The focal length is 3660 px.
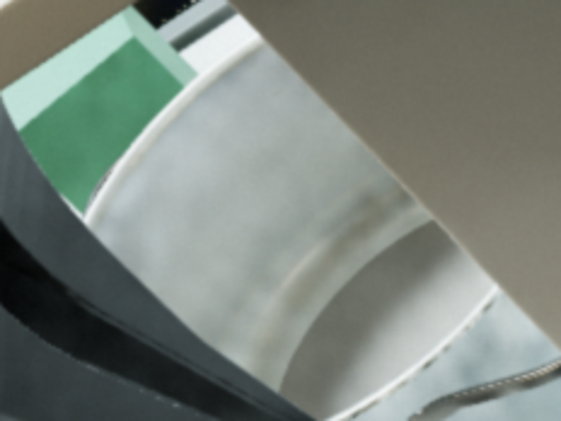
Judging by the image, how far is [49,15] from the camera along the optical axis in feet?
1.39

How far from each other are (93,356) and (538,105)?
6.76 inches

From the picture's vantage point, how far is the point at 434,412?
66.3 cm

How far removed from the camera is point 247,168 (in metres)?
0.76

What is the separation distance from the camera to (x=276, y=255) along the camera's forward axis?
77.3cm

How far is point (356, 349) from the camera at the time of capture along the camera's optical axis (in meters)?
0.75

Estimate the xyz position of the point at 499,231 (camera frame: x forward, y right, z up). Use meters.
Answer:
(0.512, 0.031, -0.003)

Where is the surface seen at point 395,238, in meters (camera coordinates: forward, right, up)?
(0.768, 0.024, -0.006)

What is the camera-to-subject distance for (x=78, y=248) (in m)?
0.63

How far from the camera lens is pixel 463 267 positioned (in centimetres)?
74.9

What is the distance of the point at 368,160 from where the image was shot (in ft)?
2.53

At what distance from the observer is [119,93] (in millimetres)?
832

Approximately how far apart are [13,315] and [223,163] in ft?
0.42

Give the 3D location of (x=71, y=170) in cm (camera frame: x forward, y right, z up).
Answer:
(84.0, -4.8, 0.9)
